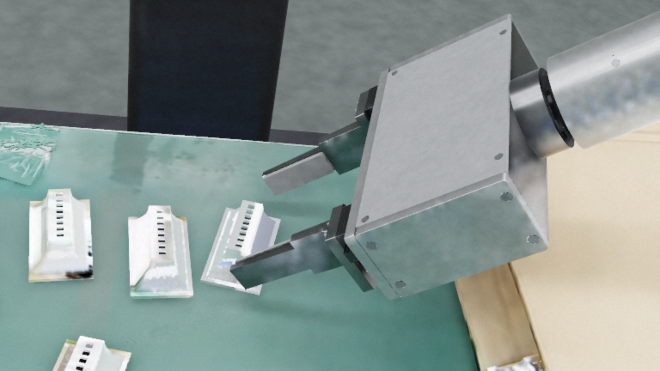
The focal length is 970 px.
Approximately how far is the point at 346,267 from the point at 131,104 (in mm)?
639

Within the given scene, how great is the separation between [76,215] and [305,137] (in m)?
1.322

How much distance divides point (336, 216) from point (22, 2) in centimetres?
177.7

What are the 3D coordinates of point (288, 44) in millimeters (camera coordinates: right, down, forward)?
(-91, -309, 2107)

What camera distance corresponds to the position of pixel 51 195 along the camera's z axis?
1.798 feet

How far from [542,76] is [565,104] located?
36 millimetres

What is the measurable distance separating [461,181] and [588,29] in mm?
2056

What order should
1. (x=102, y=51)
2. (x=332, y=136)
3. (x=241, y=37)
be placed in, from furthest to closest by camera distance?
(x=102, y=51), (x=241, y=37), (x=332, y=136)

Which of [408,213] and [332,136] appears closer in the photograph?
[408,213]

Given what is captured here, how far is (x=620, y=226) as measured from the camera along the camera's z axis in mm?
575

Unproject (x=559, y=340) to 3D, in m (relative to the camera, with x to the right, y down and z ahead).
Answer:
(0.118, 0.080, 0.497)

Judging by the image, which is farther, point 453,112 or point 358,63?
point 358,63

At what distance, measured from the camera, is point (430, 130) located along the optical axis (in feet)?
1.569

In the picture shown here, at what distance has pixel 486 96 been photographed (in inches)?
18.61

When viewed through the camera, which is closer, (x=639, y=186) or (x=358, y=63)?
(x=639, y=186)

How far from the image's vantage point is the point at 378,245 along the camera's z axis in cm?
44.5

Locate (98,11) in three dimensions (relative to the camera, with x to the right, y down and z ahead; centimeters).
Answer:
(-50.1, -37.6, 208.8)

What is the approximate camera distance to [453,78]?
50.6cm

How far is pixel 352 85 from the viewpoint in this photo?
2.027m

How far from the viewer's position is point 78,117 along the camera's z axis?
5.929ft

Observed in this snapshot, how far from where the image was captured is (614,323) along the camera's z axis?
0.513 metres

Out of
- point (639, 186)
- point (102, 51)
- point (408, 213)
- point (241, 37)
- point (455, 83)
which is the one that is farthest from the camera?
point (102, 51)

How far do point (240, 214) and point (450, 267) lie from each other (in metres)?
0.158
